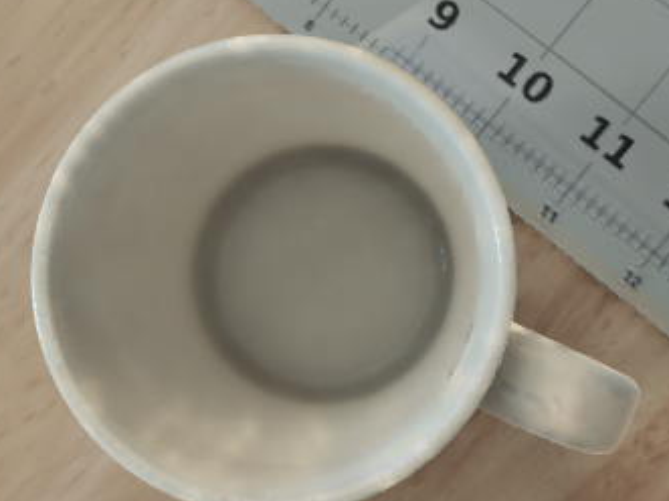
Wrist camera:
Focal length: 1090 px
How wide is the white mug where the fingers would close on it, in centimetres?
about 8.1 cm
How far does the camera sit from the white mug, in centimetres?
about 27.2 cm
